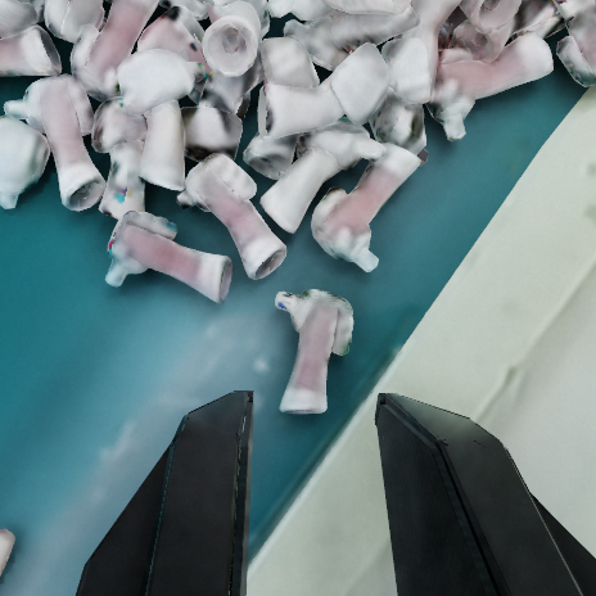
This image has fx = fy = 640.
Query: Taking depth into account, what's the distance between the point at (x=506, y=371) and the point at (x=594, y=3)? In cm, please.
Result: roughly 6.6 centimeters
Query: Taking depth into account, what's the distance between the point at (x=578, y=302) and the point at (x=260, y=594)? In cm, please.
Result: roughly 8.2 centimeters
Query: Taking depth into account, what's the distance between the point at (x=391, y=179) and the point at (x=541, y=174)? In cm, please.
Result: roughly 3.2 centimeters
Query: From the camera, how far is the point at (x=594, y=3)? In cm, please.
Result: roughly 12.3 centimeters
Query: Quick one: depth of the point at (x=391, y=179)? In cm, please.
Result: roughly 12.0 centimeters
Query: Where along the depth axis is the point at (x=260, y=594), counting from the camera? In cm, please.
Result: roughly 11.7 centimeters
